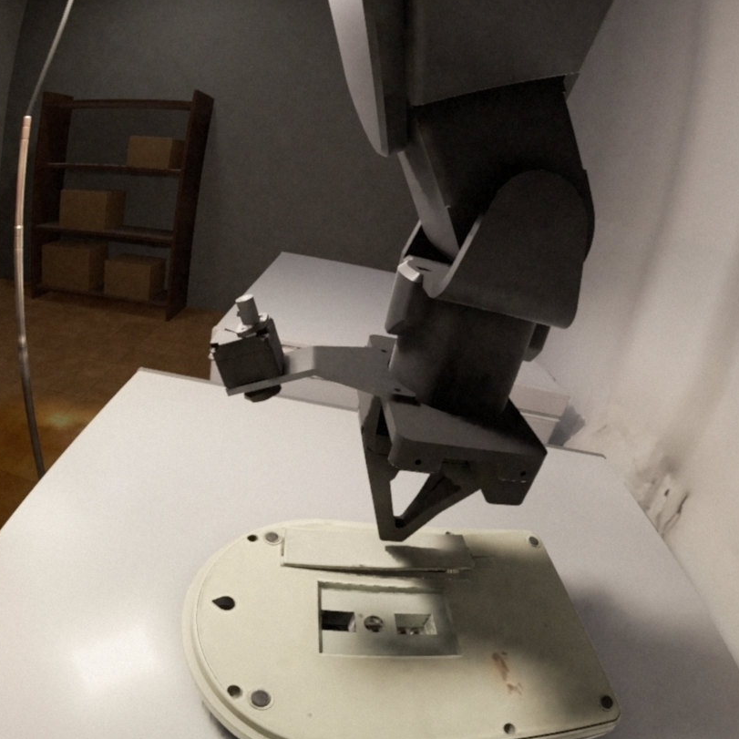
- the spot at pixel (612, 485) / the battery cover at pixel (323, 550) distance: 378 mm
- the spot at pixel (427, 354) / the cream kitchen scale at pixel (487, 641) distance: 156 mm
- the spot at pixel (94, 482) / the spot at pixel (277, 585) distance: 173 mm
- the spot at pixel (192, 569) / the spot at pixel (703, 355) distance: 616 mm
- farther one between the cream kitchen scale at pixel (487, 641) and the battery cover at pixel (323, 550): the battery cover
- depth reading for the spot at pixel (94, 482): 282 mm
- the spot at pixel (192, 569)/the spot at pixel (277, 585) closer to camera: the spot at pixel (277, 585)
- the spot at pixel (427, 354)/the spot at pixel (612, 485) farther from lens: the spot at pixel (612, 485)
